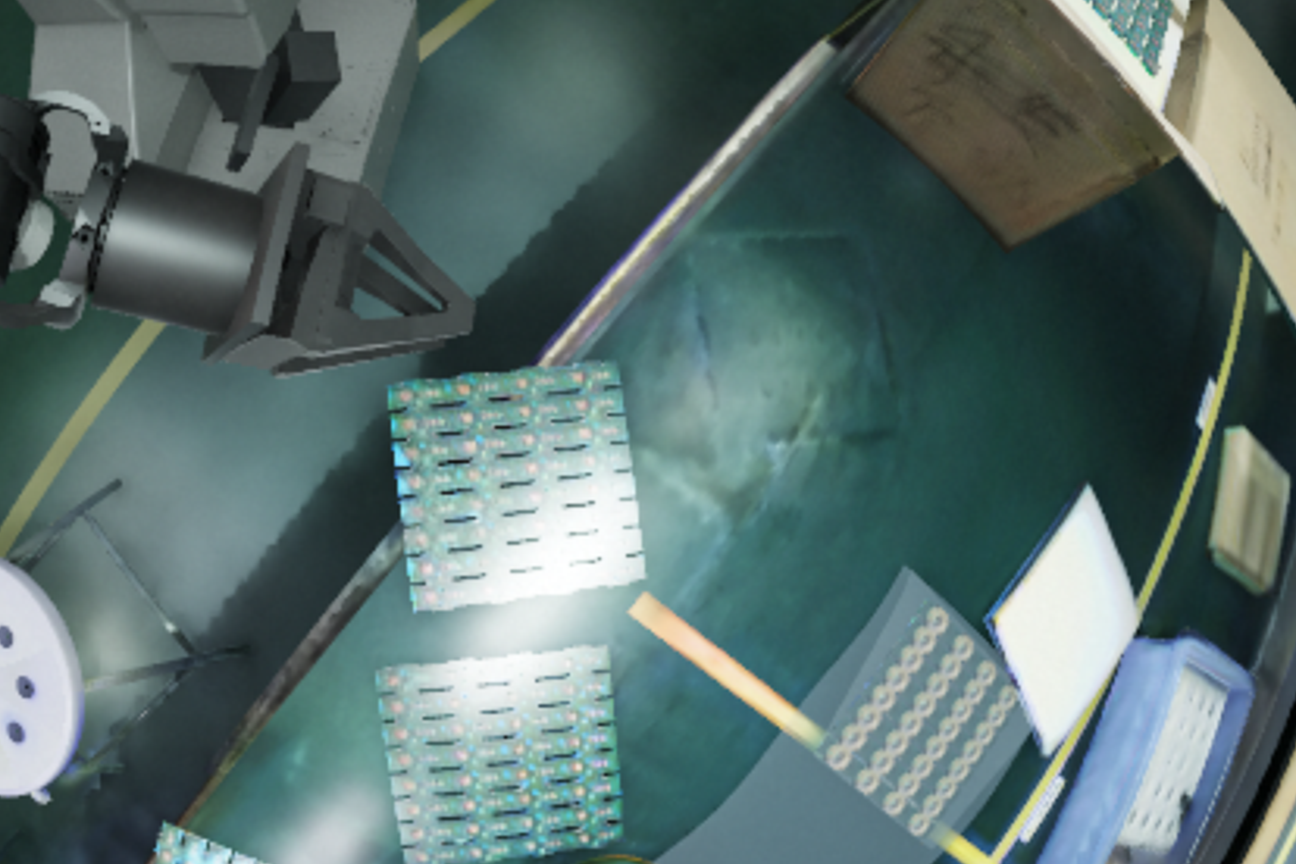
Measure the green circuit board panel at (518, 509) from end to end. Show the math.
Real span ≈ 13.0 cm
Edges: (502, 372), (529, 594)
Span in pixels = √((529 - 502)² + (594 - 372)²) = 224 px
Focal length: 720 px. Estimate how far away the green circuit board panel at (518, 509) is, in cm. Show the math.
Depth = focal length × real span / span in pixels = 720 × 13.0 / 224 = 41.8 cm
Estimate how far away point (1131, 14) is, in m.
0.331
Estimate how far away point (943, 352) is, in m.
0.474
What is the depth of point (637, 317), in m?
0.439
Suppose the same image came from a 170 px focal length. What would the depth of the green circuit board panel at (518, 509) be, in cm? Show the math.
Depth = focal length × real span / span in pixels = 170 × 13.0 / 224 = 9.9 cm
